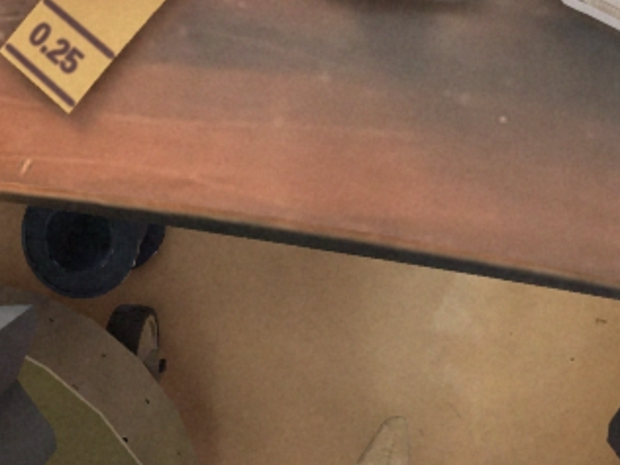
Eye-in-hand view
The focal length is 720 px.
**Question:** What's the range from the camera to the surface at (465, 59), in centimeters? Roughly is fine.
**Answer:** 21

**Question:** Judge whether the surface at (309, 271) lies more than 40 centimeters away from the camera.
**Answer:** Yes

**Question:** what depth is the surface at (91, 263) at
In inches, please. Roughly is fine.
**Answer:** 35

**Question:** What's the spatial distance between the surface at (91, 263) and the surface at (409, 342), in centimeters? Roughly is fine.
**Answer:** 45

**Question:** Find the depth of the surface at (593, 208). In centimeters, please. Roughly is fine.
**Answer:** 22

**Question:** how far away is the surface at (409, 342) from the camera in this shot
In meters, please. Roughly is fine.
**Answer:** 1.01

